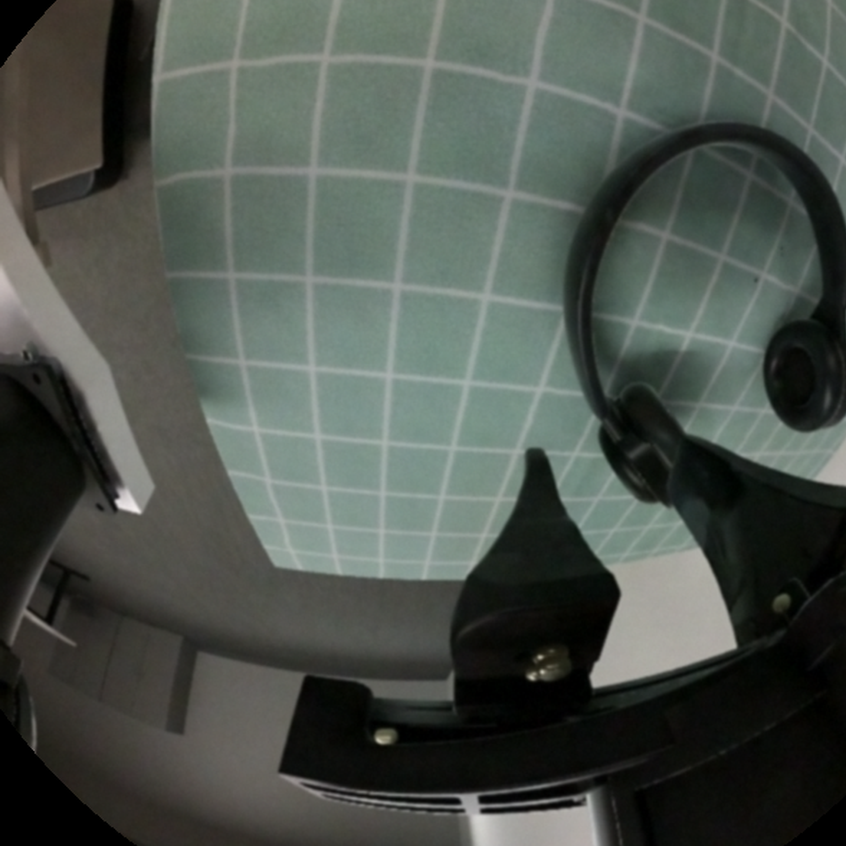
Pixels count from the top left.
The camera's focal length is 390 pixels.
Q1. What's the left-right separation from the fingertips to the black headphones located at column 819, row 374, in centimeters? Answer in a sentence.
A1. The left/right gap between the gripper fingers and the black headphones located at column 819, row 374 measures 14.6 centimeters right.

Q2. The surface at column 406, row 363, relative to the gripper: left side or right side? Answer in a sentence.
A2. Horizontally, the surface at column 406, row 363 is offset from the gripper to the left.

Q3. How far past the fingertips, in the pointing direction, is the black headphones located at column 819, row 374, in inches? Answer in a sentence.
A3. The approach-axis offset between the TCP and the black headphones located at column 819, row 374 is 1.5 inches.

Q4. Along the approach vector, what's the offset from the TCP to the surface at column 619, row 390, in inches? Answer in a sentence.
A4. For the fingertips to be even with the surface at column 619, row 390, the arm must advance 3.7 inches.

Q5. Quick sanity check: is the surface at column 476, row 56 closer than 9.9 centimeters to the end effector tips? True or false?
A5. False

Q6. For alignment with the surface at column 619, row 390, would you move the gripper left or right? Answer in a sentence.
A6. From the hand's current position, the surface at column 619, row 390 is to the right.

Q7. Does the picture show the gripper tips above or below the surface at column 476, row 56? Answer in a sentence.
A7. In the picture, the gripper tips are below the surface at column 476, row 56.

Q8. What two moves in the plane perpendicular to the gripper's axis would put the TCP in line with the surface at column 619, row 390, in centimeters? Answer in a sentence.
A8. The in-plane displacement from the gripper axis to the surface at column 619, row 390 amounts to 4.2 centimeters right and 1.2 centimeters down.

